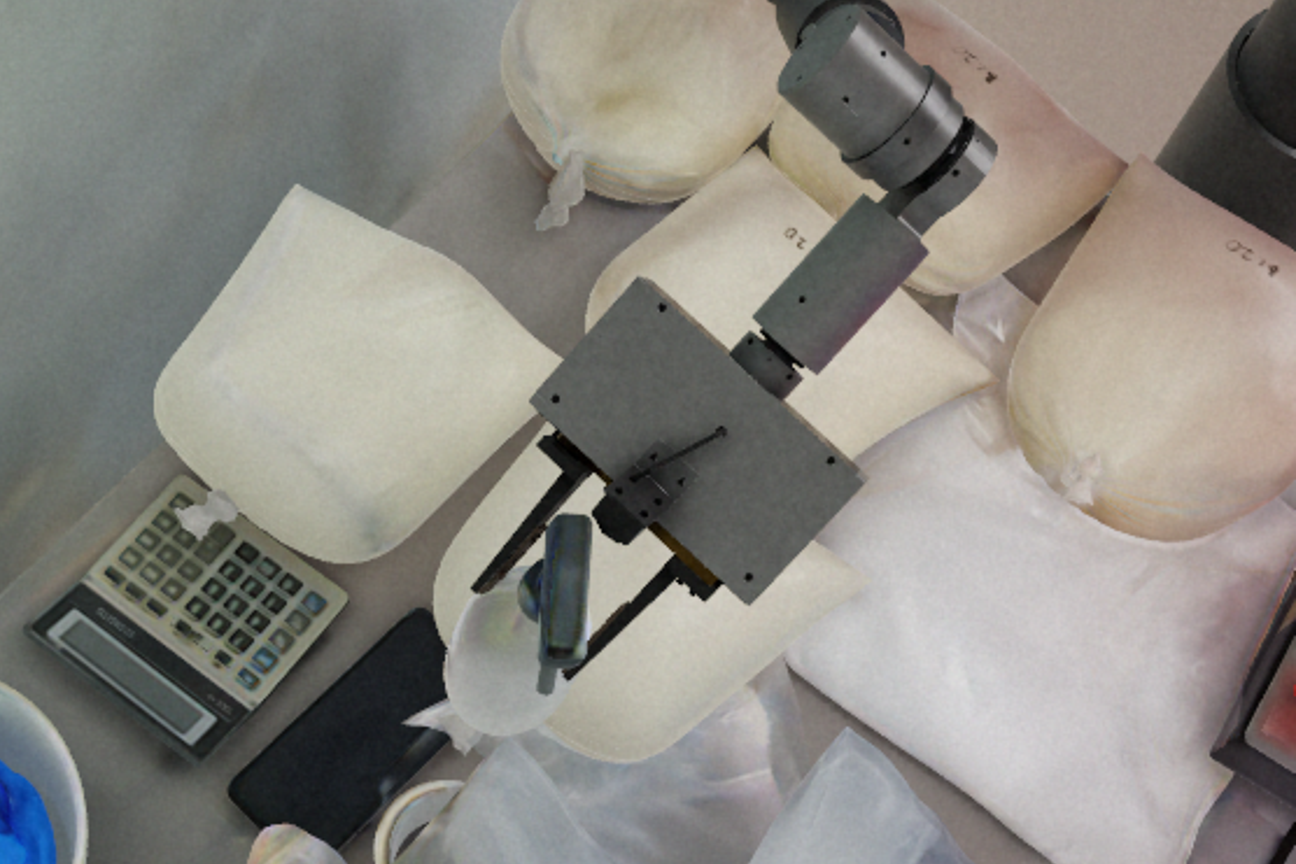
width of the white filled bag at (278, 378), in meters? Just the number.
0.20
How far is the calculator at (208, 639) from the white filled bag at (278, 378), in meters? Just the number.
0.19
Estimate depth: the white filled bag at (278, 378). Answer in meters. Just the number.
1.17
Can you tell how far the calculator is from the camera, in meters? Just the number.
1.23
